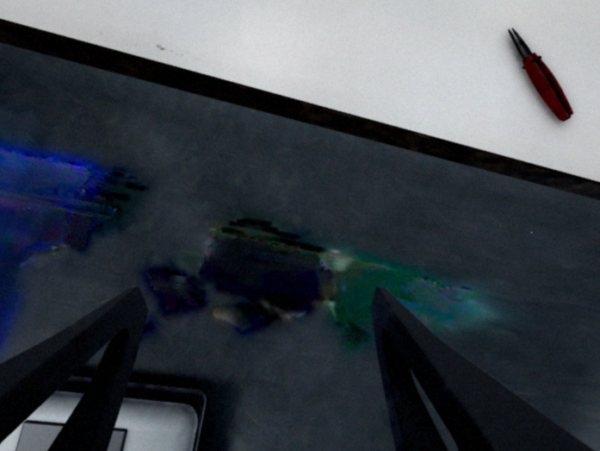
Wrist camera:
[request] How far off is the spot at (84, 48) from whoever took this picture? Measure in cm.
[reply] 21.7 centimetres
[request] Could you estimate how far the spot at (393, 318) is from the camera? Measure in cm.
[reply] 9.6 centimetres
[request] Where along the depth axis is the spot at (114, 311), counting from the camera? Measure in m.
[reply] 0.097 metres
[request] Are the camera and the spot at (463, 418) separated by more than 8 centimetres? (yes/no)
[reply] no
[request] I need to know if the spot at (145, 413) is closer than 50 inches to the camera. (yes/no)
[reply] yes
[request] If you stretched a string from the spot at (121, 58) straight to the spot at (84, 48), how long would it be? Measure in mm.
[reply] 25 millimetres
